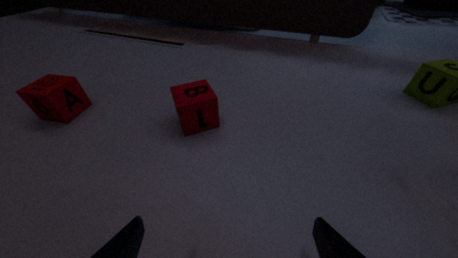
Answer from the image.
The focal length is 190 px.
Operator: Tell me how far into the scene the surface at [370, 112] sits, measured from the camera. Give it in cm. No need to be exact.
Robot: Approximately 28 centimeters
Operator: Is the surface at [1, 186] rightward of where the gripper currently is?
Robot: No
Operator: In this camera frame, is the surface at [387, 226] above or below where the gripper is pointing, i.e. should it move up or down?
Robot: Down
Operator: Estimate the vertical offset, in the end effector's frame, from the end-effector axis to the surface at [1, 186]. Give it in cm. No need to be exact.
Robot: 6 centimeters down
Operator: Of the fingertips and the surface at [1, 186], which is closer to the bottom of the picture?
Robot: The fingertips
